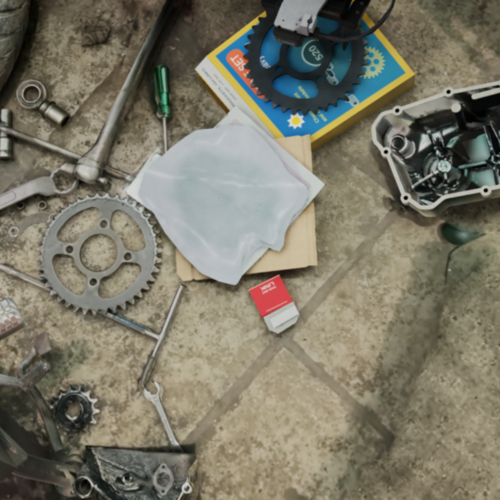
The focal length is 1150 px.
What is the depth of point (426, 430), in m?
1.677
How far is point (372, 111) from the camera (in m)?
1.768
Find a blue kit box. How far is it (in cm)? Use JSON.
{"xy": [230, 75], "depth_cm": 177.3}
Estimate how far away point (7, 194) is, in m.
1.785
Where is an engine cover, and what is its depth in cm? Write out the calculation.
Pixel: (488, 144)
Edges: (448, 87), (480, 200)
Apparent span = sqrt((480 - 448)^2 + (200 - 87)^2) = 117 px
Real span ≈ 17.6 cm
Distance = focal length * real span / apparent span = 1150 * 17.6 / 117 = 173.0 cm
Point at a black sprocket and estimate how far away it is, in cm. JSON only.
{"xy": [264, 79], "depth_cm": 175.6}
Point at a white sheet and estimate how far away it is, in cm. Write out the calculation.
Pixel: (221, 221)
Edges: (178, 142), (266, 246)
Apparent span = sqrt((266 - 178)^2 + (246 - 142)^2) = 136 px
Real span ≈ 21.6 cm
Distance = focal length * real span / apparent span = 1150 * 21.6 / 136 = 182.6 cm
